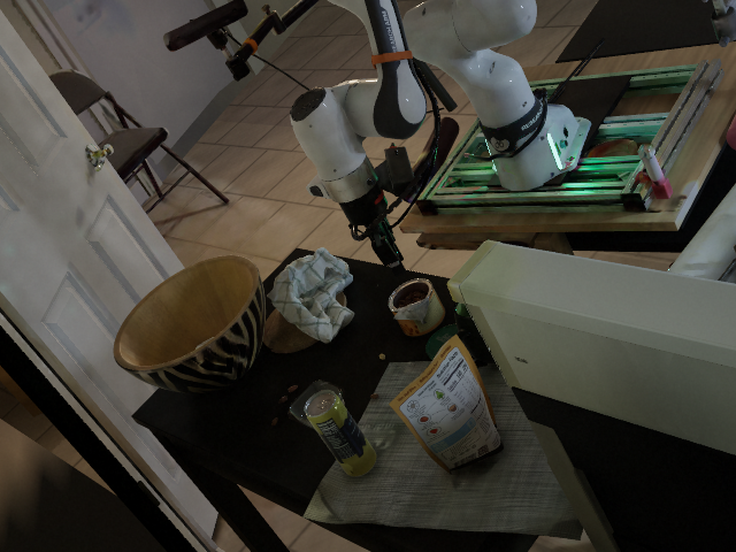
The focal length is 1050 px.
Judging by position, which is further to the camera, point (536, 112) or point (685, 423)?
point (536, 112)

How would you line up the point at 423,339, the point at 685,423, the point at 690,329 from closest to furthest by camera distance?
the point at 690,329, the point at 685,423, the point at 423,339

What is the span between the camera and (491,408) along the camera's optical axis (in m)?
1.560

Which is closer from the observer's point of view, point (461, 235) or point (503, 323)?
point (503, 323)

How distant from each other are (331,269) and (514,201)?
1.245 feet

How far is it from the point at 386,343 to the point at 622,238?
1.722 feet

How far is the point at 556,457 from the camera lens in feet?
4.246

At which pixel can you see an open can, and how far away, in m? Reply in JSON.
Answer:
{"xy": [408, 319], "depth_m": 1.823}

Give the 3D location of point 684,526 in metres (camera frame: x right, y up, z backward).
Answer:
(0.367, -0.290, -1.214)

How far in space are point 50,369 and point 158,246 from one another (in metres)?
0.769

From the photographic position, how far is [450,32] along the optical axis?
1.841 m

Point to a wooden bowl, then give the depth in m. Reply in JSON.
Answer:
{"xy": [142, 349], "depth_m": 2.037}

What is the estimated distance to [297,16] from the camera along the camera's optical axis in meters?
2.215

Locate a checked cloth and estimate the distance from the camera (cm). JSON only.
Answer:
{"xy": [315, 300], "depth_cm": 198.3}

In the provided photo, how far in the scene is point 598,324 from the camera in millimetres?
1004

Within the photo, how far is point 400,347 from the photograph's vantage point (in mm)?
1853

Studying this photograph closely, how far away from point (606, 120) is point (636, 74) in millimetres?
157

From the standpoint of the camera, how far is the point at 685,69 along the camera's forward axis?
2.078 m

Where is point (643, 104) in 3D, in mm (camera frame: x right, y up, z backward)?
(559, 349, -2127)

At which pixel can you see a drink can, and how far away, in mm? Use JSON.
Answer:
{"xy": [335, 432], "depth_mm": 1584}

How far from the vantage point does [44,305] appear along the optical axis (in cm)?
249.0
